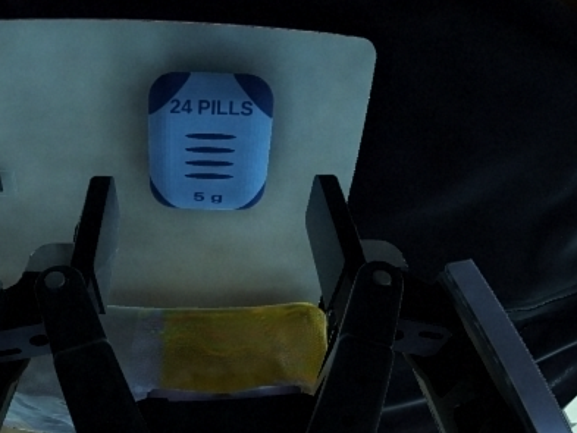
Operator: closer to camera: point (206, 44) or point (141, 310)?
Robot: point (206, 44)
Operator: quick check: point (455, 8) or point (372, 369) closer to cam?
Robot: point (372, 369)
Operator: Find the distance between the light blue box at (198, 141) and the camera.
Robot: 5.6 inches
Operator: Depth reading at point (373, 122)?
Robot: 7.0 inches
Operator: need distance point (206, 44) to point (567, 28)
Robot: 5.7 inches
Operator: Give me the depth of point (567, 28).
Robot: 5.9 inches
